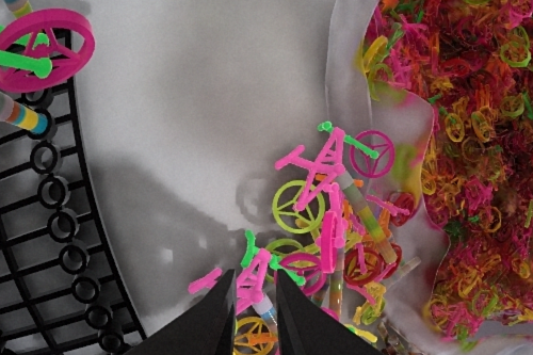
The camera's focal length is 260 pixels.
pre-approach end effector alignment for pixel (79, 114) (cm; count left and down as positive) = 7.8, -7.5
pixel (446, 263) left/right of gripper = right
move to pixel (361, 322) in tool frame (cm; count left and down and forward as positive) = -9.3, 10.2, 5.1
fingertip advance needed to reach pixel (446, 263) (cm) = 10.0
pixel (79, 114) along-axis offset from the jaw tips (cm) = 1.4
